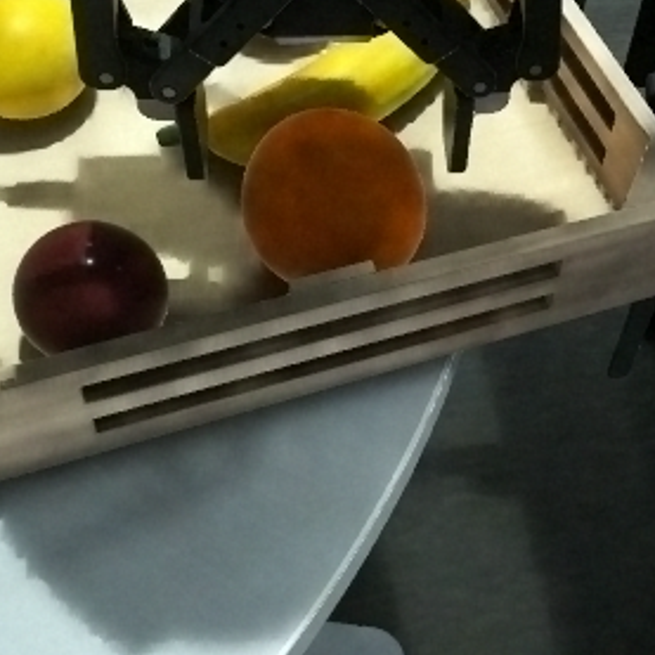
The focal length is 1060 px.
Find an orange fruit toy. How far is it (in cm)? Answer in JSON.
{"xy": [327, 159], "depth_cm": 37.1}
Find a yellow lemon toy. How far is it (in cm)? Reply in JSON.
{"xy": [31, 24], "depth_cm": 42.9}
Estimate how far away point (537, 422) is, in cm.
126.5
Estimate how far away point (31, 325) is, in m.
0.365
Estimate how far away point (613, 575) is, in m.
1.157
